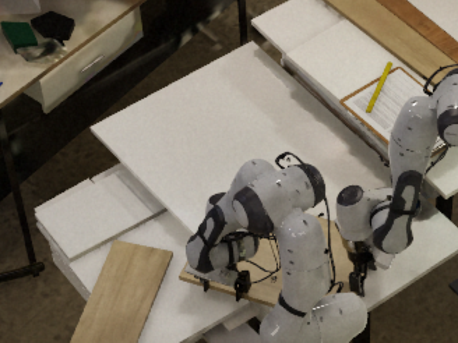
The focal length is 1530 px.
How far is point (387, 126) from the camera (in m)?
4.235
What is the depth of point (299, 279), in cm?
341.0
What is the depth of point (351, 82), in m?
4.355
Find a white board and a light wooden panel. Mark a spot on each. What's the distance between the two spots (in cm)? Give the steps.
White board: at (83, 214), depth ≈ 428.9 cm
Light wooden panel: at (127, 292), depth ≈ 410.5 cm
Offset across the image ≈ 25.1 cm
Depth offset = 428.9 − 410.5 = 18.4 cm
Distance = √(offset across the image² + depth offset²) = √(25.1² + 18.4²) = 31.1 cm
